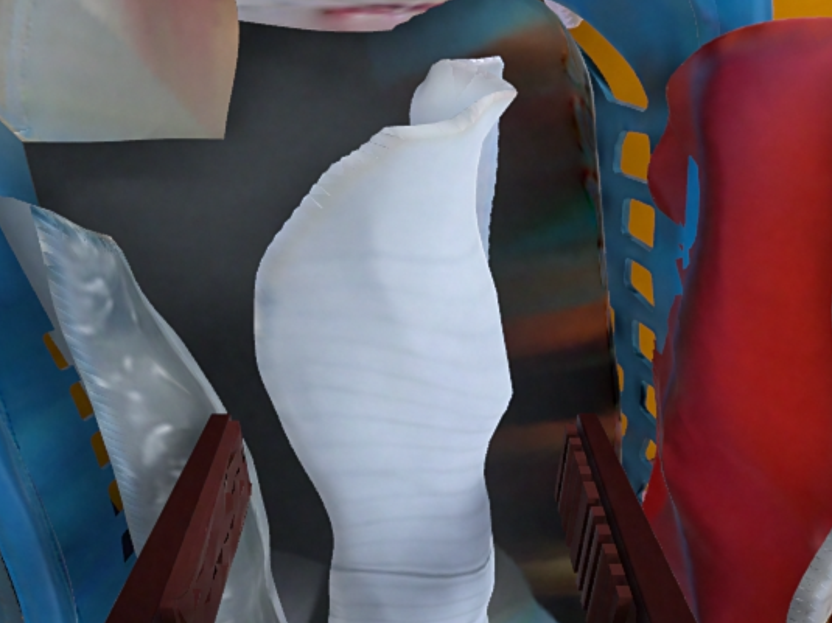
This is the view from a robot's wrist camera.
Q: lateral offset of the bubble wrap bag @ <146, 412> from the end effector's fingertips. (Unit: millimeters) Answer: left by 56mm
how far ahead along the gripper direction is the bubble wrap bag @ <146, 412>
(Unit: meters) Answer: 0.007m
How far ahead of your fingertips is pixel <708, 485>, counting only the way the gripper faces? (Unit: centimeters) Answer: 1.3cm
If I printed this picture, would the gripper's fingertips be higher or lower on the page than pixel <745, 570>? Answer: higher
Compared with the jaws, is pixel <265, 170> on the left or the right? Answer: left
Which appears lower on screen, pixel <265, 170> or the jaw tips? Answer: the jaw tips
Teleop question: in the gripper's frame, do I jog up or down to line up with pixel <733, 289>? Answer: up
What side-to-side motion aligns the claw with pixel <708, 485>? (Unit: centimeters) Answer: right by 7.5cm
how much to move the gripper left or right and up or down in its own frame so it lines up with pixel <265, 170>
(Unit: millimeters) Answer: left by 38mm and up by 40mm
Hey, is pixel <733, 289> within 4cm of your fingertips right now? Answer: no
